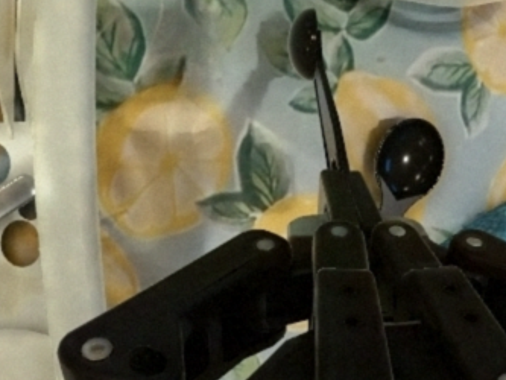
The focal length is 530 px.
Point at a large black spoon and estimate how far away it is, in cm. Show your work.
Pixel: (409, 148)
Opposite edges: (409, 118), (409, 208)
Span in the image = 208 - 118 = 90 px
Physical span: about 5.0 cm
Depth = focal length * physical span / span in the image = 530 * 5.0 / 90 = 29.4 cm
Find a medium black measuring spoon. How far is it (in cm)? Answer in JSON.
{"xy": [306, 47], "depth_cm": 23.1}
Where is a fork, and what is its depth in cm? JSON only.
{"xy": [25, 189], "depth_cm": 25.7}
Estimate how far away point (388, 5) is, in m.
0.297
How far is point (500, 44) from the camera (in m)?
0.309
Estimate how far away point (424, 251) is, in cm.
11.6
